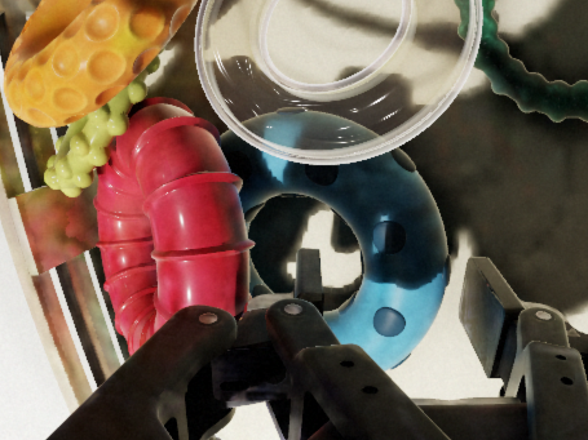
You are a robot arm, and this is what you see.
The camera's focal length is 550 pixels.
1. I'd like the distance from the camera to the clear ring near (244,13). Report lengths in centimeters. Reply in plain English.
Somewhere near 15.0 cm.
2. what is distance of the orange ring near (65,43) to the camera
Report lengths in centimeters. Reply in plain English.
Maybe 13.1 cm.
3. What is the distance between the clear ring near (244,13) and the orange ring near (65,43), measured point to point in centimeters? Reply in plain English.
I'd say 5.1 cm.
